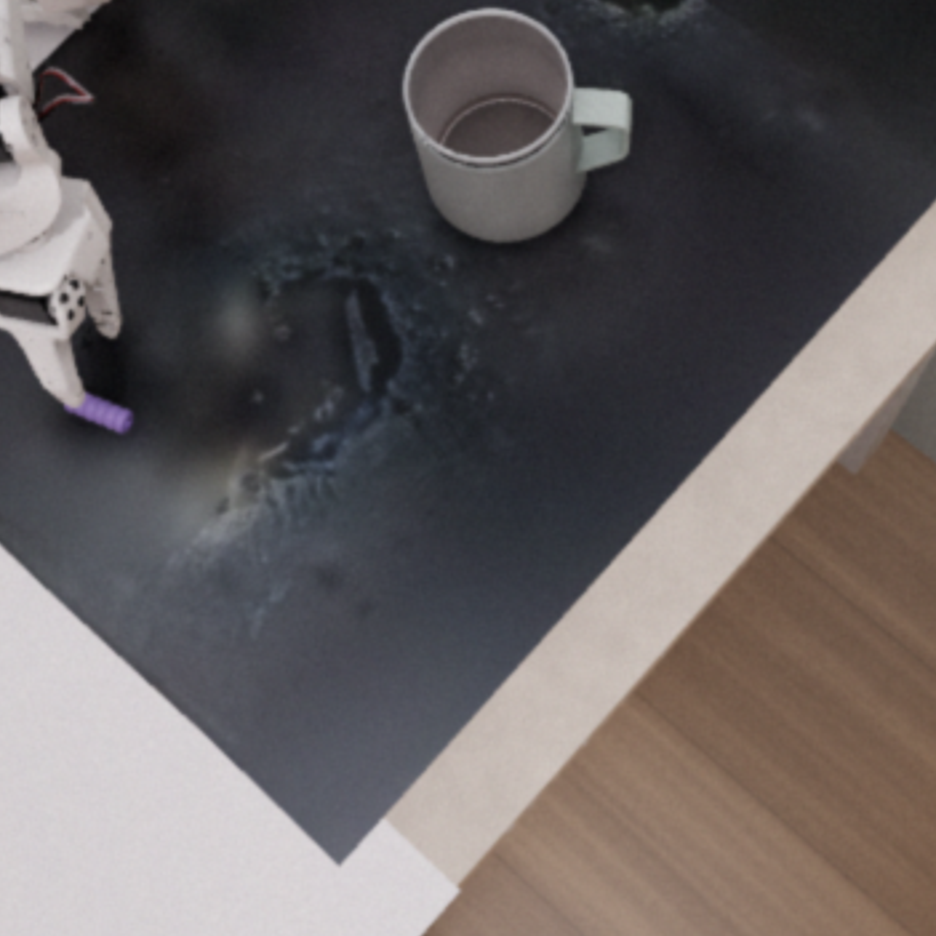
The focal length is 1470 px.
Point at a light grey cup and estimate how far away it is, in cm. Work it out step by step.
Position in the image: (484, 84)
Edge pixels: (421, 41), (578, 198)
Size in pixels = sqrt((578 - 421)^2 + (198 - 41)^2) = 222 px
Actual size: about 12.3 cm
Distance from the camera = focal length * actual size / size in pixels = 1470 * 12.3 / 222 = 81.4 cm
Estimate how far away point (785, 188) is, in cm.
83.0
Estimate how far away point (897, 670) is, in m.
1.49
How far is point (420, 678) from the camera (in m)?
0.77
